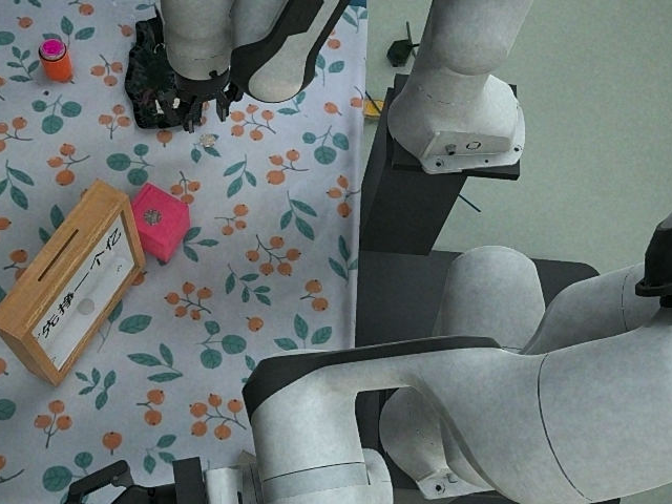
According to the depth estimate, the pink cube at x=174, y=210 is one thousand two hundred fifty-nine millimetres from the camera.
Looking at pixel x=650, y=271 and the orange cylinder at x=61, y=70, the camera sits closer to pixel x=650, y=271.
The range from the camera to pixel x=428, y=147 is one thousand three hundred fifty-eight millimetres.
